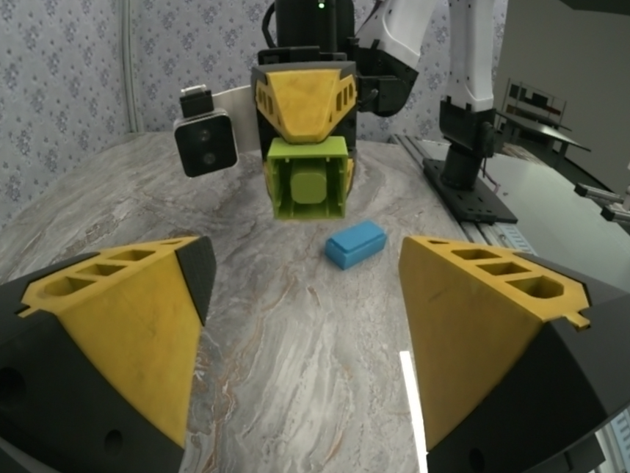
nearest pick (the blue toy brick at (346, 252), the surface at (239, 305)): the surface at (239, 305)
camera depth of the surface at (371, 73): 24 cm
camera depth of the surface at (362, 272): 29 cm
